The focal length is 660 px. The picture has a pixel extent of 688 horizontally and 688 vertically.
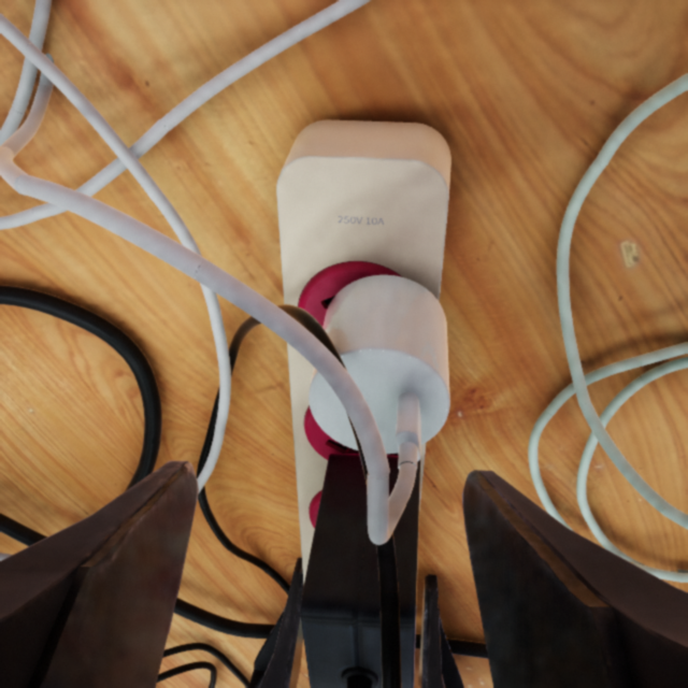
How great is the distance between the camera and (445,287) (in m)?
0.220

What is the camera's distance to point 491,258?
212mm

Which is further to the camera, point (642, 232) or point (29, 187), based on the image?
point (642, 232)

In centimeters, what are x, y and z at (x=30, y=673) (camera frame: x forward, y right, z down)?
(7.8, -3.7, 3.9)

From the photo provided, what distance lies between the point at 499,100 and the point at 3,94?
147mm

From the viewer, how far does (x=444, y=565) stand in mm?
306

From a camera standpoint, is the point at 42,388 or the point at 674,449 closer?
the point at 674,449

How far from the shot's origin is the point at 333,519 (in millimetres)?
197

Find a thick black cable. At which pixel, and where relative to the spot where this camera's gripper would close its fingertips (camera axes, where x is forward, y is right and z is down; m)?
(18,296), offset (0.092, -0.113, -0.041)

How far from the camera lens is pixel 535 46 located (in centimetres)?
17.4

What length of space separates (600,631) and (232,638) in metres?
0.328

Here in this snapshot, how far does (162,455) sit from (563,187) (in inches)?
7.62

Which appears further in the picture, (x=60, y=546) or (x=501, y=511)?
(x=501, y=511)

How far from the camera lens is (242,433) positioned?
272 mm

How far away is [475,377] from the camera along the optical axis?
0.789 feet

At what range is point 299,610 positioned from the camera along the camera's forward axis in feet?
0.981

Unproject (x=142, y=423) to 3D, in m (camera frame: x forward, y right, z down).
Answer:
(0.276, -0.084, 0.033)

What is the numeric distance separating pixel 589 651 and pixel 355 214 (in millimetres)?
122
